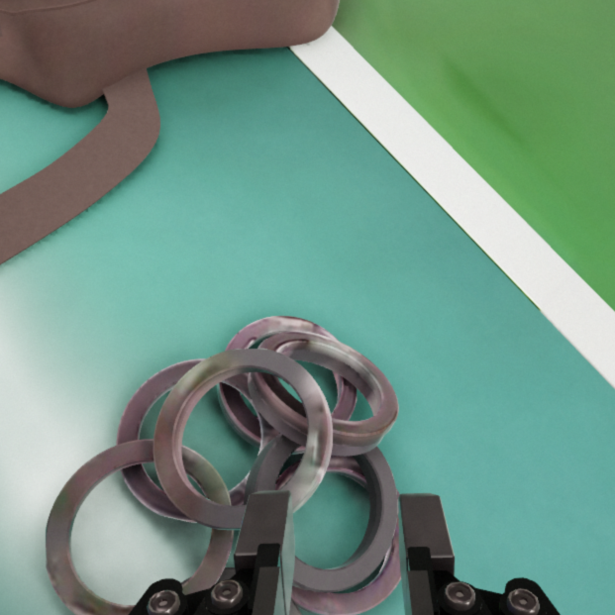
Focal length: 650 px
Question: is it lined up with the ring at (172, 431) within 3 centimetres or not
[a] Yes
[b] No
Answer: [b] No

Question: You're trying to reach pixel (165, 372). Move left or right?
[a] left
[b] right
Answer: [a] left

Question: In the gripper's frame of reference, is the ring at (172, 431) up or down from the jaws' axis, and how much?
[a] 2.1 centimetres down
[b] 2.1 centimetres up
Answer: [a] 2.1 centimetres down

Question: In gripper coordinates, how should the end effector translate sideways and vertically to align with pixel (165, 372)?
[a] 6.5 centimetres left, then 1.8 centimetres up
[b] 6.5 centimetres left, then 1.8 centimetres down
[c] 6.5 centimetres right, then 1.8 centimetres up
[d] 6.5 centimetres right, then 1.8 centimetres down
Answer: [b] 6.5 centimetres left, then 1.8 centimetres down

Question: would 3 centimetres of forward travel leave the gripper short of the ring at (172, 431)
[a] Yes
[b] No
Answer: [a] Yes

